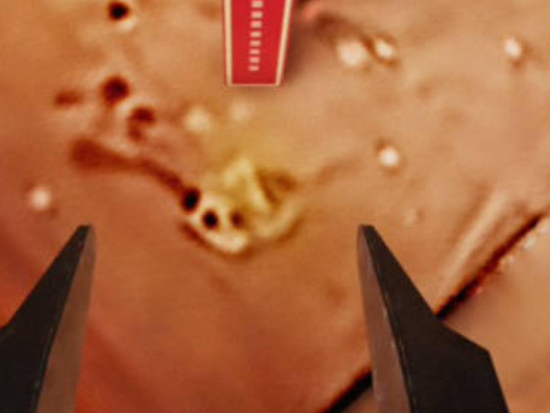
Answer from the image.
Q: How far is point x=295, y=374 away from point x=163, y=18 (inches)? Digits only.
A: 4.9
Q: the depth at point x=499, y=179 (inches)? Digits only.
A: 10.3
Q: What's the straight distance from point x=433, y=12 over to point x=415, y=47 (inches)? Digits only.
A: 0.6
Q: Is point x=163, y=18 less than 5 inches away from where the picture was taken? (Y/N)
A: N
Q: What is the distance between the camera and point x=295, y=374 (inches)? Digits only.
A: 9.6
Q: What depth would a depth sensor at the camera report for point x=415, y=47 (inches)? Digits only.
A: 10.7
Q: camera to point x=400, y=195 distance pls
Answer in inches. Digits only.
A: 10.2
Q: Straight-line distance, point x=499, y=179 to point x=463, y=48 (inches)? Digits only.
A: 1.8
